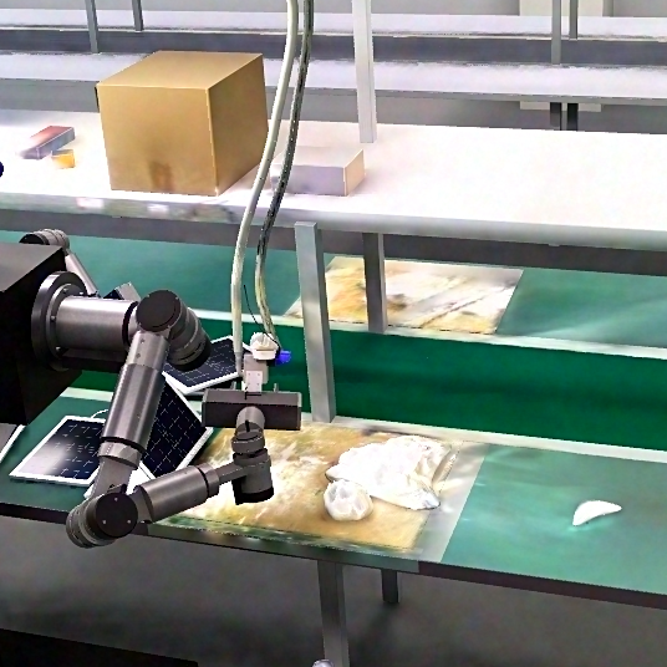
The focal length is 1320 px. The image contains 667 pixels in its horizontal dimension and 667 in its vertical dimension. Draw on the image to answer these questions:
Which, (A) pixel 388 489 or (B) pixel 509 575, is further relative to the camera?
(A) pixel 388 489

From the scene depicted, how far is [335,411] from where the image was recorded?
256.1cm

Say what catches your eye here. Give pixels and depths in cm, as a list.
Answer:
- brown cardboard box (162, 133): 243.8 cm
- marbled flat sheet (439, 284): 309.6 cm
- white crumpled mound (405, 479): 230.1 cm

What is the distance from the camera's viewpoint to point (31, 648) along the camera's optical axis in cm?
259.7

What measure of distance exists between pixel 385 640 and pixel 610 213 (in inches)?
49.89

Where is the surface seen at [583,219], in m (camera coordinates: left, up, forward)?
(-0.425, 0.194, 2.245)

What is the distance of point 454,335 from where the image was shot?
285.0 cm

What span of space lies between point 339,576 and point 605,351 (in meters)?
0.717

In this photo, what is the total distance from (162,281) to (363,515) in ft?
3.854

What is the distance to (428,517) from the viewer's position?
2233 millimetres

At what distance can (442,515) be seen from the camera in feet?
7.331

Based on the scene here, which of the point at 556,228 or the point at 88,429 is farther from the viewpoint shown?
the point at 88,429

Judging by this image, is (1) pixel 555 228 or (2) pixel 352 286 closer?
(1) pixel 555 228

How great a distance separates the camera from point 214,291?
3.145m

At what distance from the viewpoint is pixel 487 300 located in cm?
299.7

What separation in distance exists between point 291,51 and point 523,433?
0.839 metres

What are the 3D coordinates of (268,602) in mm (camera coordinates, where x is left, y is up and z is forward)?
(157, -650, 3223)

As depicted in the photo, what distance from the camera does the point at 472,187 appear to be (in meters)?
2.427
